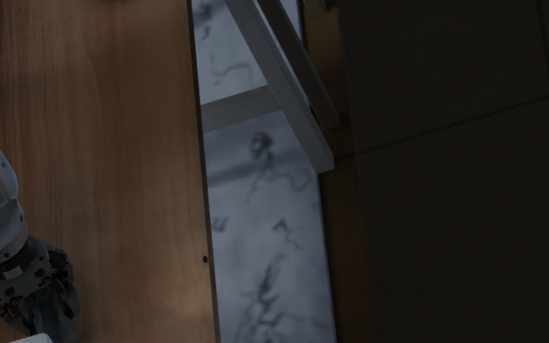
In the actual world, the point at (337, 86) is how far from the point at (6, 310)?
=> approximately 4.3 feet
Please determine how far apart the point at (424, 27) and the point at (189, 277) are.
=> approximately 4.2 feet
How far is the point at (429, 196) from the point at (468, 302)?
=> approximately 0.7 feet
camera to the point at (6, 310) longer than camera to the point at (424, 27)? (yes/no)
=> no
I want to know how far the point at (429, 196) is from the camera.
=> approximately 17.5 feet
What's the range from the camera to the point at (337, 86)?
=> approximately 18.2 feet
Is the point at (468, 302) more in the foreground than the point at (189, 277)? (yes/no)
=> no
